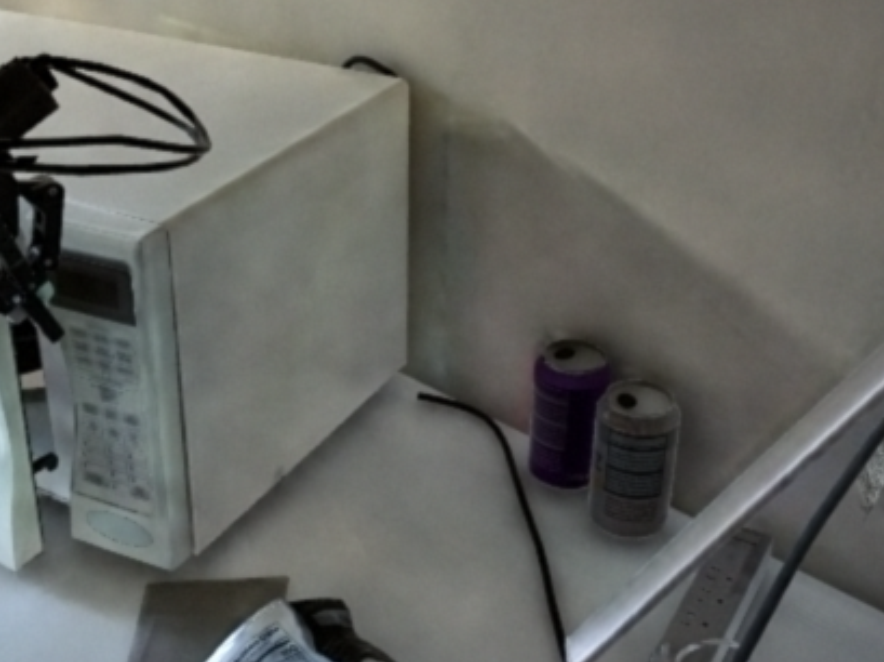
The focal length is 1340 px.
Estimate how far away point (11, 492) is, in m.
1.024
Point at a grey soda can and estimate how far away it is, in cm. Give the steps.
Location: (647, 414)
Edge pixels: (623, 538), (642, 380)
Apparent size = √((642 - 623)² + (538 - 380)²) = 159 px
True size ≈ 13.0 cm
Distance from the camera = focal length · true size / apparent size = 1340 · 13.0 / 159 = 109.6 cm
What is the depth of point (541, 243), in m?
1.170
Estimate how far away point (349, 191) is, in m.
1.154
